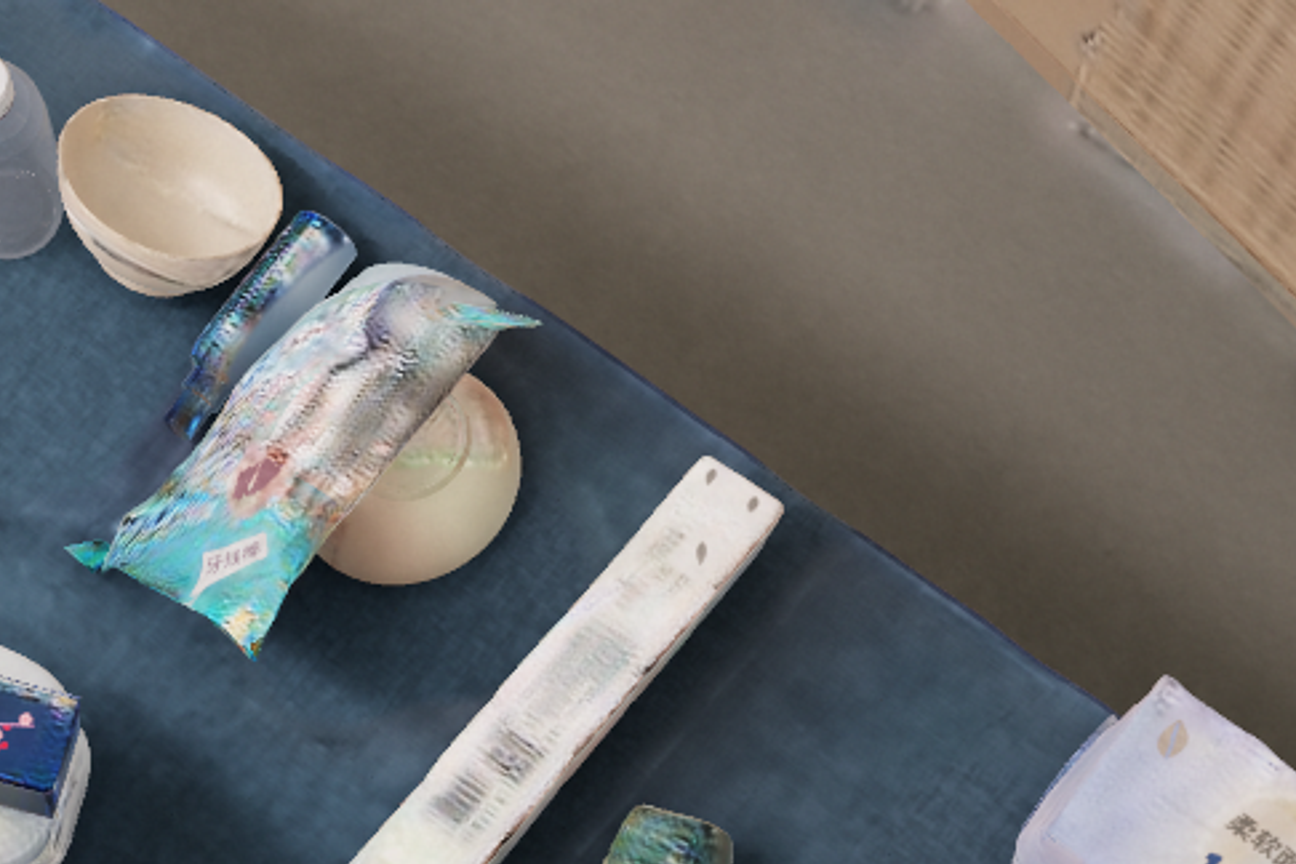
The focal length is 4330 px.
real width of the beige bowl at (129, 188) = 0.4 ft
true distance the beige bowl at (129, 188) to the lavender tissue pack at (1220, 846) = 2.1 ft
